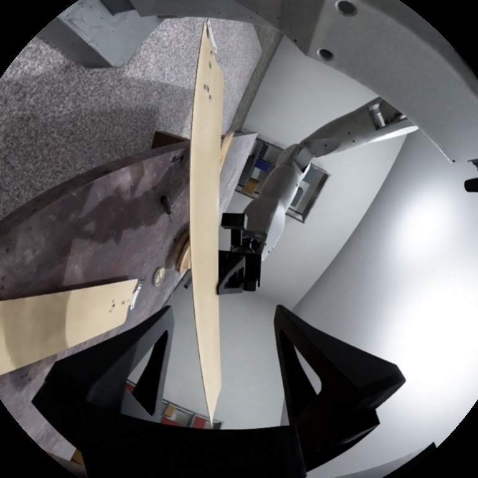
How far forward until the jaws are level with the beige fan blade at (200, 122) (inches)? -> 5.0 in
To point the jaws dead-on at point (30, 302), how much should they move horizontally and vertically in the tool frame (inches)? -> left: 9.6 in, then down: 1.6 in
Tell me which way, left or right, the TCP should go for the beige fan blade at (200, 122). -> left
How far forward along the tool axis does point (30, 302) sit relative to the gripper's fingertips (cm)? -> 2.4 cm
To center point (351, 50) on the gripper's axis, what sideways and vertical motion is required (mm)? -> right: 205 mm, then up: 306 mm
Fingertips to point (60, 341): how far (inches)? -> 12.4 in
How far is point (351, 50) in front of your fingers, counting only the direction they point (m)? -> 0.191 m
